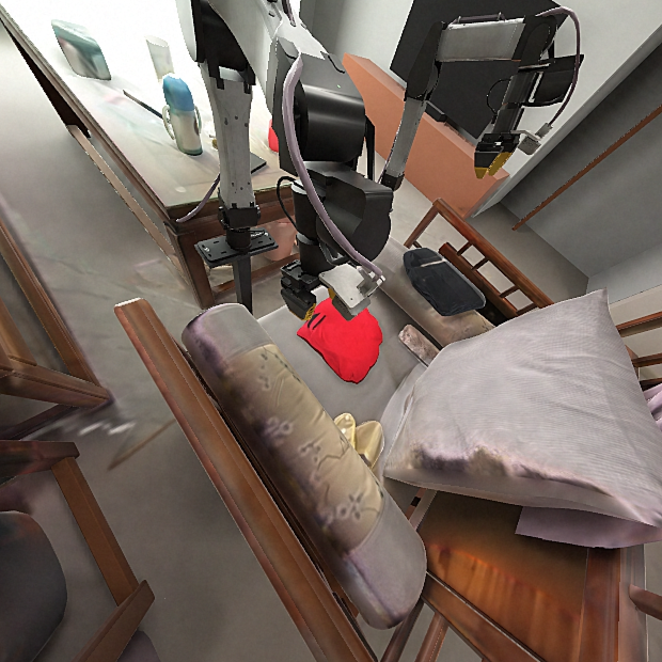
| farther target (the drinking glass at (161,50), the dark folded cloth at (445,298)) | the drinking glass |
| the bolster cushion at (331,471) depth value | 13.5 inches |
| range to the green white container at (83,57) | 25.6 inches |
| lens-to-pixel (59,297) distance | 33.1 inches |
| the grey cushion at (573,420) depth estimate | 10.8 inches |
| distant one of pixel (497,420), pixel (359,355) | pixel (359,355) |
| the tall bottle at (184,127) depth from viewpoint | 24.0 inches |
| distance from the grey cushion at (573,420) to the tall bottle at (184,127) | 42.9 inches |
